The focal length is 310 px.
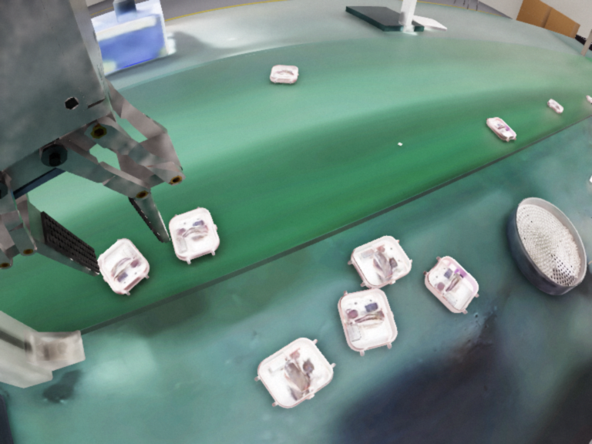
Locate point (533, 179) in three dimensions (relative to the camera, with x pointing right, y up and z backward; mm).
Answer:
(331, 60, -335)

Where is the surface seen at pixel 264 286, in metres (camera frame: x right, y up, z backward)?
(-0.025, -0.051, -0.239)

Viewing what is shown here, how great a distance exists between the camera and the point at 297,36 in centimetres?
53.3

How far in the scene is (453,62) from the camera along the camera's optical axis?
531mm

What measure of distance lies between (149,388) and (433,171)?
35.1cm

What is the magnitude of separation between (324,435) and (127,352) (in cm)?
15.9

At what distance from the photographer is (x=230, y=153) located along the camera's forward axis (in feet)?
1.066

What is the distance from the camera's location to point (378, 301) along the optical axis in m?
0.230

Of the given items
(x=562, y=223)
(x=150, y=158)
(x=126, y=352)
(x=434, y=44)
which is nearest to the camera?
(x=150, y=158)

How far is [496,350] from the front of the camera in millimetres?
208

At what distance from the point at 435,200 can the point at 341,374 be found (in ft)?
0.662

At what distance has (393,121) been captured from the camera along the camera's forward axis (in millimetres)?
375

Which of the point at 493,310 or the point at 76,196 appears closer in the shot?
the point at 493,310

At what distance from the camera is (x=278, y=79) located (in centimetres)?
40.8

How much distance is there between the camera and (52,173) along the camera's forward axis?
9.1cm

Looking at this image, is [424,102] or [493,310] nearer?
[493,310]

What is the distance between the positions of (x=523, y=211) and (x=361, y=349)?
25.4cm
